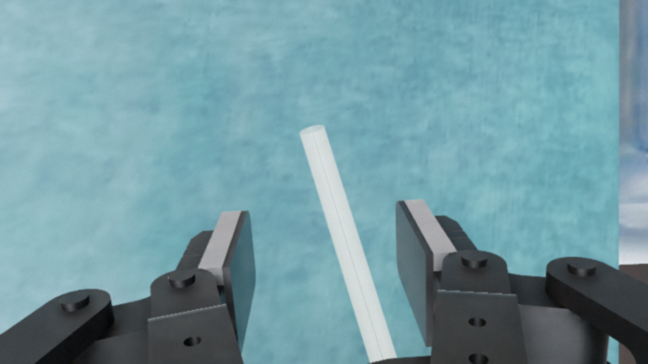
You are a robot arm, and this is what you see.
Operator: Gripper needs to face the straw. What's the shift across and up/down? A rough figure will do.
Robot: 1 centimetre right / 3 centimetres down
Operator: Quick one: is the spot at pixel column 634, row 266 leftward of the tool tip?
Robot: no
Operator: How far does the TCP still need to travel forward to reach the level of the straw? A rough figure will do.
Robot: about 8 centimetres
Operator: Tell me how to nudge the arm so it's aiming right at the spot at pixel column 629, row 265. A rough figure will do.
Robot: 28 centimetres right / 16 centimetres down
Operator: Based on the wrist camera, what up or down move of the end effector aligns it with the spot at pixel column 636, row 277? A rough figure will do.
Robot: 16 centimetres down
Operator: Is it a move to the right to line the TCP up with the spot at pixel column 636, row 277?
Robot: yes
